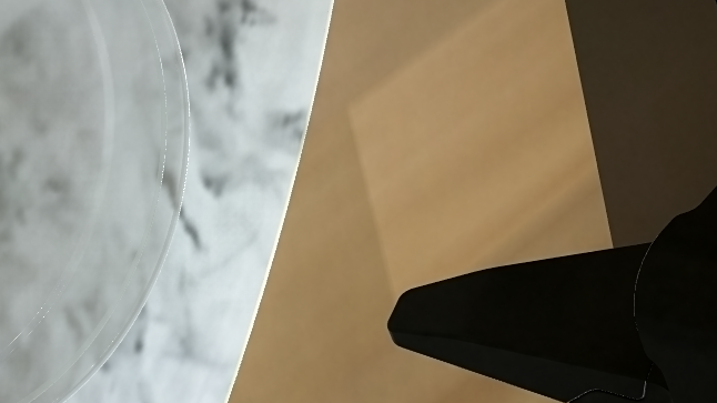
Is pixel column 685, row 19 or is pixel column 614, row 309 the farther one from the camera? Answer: Probably pixel column 685, row 19.
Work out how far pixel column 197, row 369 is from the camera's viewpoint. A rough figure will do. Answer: 0.9m.
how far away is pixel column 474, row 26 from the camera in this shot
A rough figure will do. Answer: Approximately 2.1m.
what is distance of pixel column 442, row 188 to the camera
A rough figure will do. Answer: That's 2.1m.
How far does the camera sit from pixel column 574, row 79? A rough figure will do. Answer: Pixel column 574, row 79 sits about 2.2m away.
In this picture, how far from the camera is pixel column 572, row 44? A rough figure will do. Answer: About 2.1m from the camera.
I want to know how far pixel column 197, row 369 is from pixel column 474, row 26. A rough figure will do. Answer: It comes to 1.2m.
